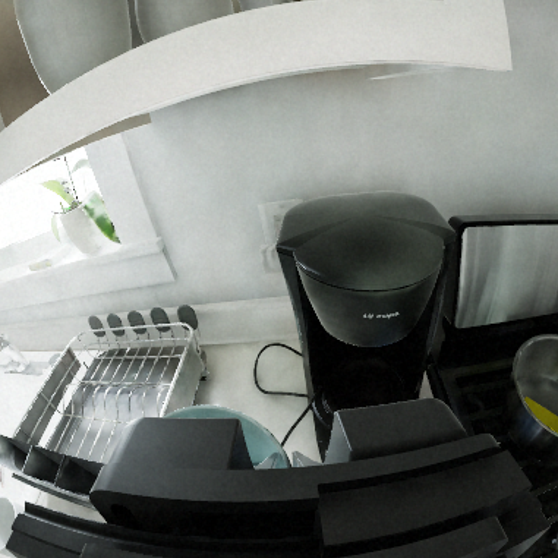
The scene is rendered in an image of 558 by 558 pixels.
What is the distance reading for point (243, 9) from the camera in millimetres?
239

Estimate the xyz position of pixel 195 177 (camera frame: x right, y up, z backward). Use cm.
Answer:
(-14.0, 17.4, -49.6)

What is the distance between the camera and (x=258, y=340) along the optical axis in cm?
65.9

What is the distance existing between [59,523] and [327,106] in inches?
19.84

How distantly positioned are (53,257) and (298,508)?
0.768 metres

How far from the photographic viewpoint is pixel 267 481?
0.104 ft

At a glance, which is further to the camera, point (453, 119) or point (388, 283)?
point (453, 119)

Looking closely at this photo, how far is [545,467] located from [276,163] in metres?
0.685

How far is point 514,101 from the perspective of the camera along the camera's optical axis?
1.182ft

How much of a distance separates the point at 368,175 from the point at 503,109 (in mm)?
280

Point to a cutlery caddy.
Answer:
(53, 467)

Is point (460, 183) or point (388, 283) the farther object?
point (460, 183)

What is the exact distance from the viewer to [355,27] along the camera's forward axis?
0.379 ft

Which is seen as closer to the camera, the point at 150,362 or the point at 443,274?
the point at 443,274

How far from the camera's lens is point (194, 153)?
1.546 ft

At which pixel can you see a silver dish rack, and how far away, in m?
(101, 391), 0.569 m

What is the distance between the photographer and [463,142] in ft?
1.379

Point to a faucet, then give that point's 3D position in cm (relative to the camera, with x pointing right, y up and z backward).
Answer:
(24, 366), at (-74.5, -24.1, -66.1)

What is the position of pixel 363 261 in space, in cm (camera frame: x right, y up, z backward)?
(7.5, 1.6, -26.7)

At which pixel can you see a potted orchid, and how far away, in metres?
(88, 229), 0.553 metres

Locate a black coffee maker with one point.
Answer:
(393,281)

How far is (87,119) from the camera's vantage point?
14.6 centimetres
